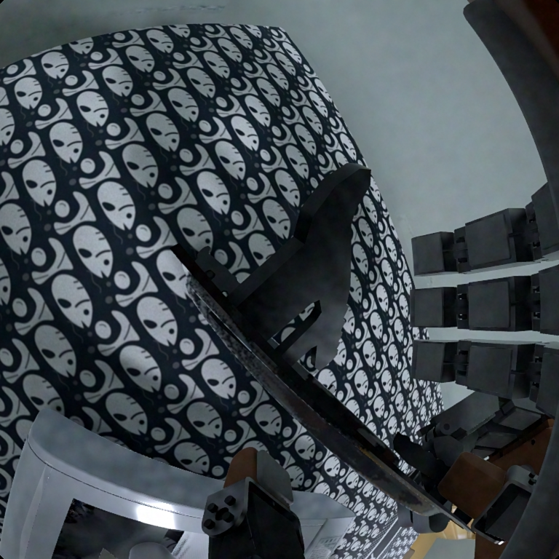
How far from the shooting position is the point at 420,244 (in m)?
0.18

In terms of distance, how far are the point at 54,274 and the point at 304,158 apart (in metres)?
0.29

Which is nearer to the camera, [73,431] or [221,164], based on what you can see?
[73,431]

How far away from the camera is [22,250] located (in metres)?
0.14

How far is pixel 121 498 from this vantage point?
0.337 feet

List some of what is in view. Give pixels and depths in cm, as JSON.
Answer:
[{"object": "black pan support tray", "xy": [322, 248], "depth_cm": 3.7}]

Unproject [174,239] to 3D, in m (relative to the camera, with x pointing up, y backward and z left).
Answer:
(0.034, -0.215, 0.089)

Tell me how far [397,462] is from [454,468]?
4.0 centimetres

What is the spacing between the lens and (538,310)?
0.317 feet

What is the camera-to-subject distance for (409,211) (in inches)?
17.24

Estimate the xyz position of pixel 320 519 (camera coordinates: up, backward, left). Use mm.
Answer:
(-230, -186, -40)

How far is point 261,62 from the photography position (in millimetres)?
283

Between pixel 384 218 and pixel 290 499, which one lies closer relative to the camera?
pixel 290 499

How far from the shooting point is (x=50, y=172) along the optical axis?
15.2 centimetres

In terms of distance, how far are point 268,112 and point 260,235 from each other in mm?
158

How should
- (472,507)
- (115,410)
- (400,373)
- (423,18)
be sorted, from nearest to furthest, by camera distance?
(472,507) → (115,410) → (423,18) → (400,373)

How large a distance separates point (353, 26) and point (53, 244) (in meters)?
0.48

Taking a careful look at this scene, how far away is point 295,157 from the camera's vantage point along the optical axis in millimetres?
300
